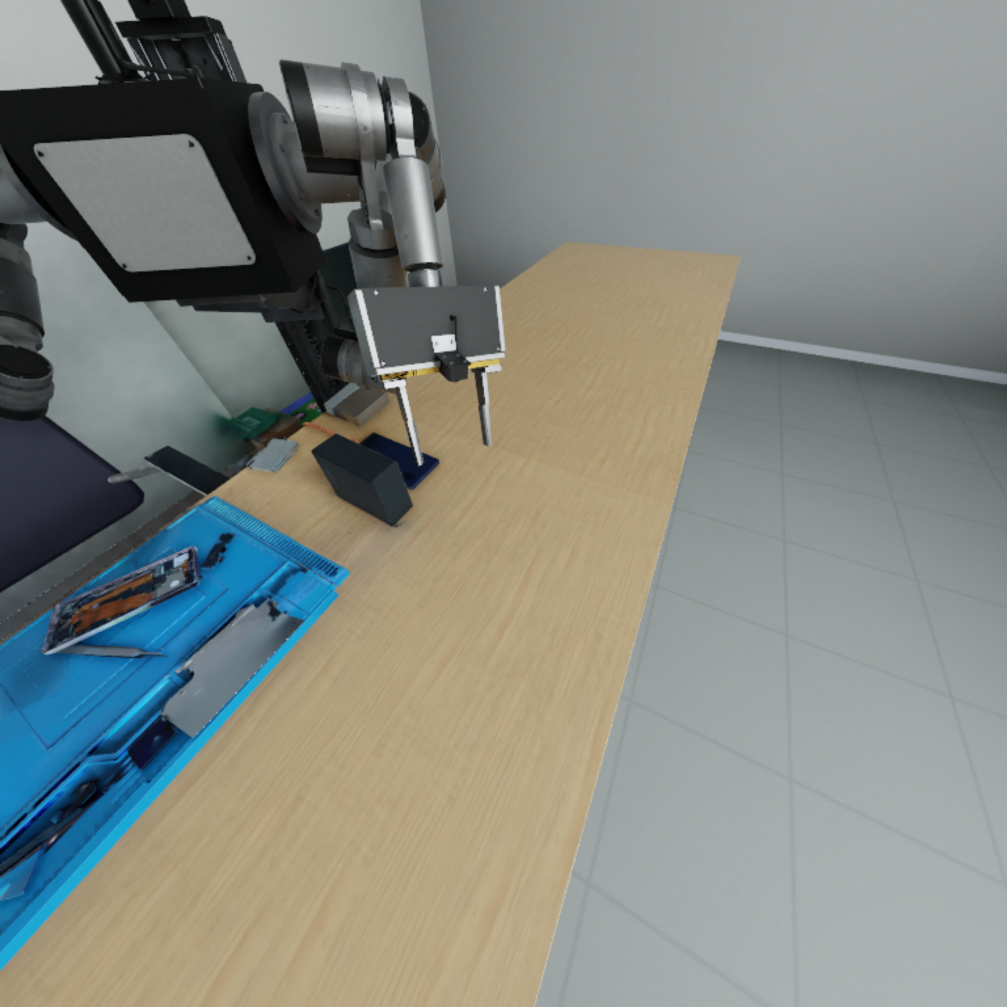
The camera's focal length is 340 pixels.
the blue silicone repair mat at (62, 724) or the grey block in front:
blue silicone repair mat
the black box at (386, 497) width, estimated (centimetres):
15.3
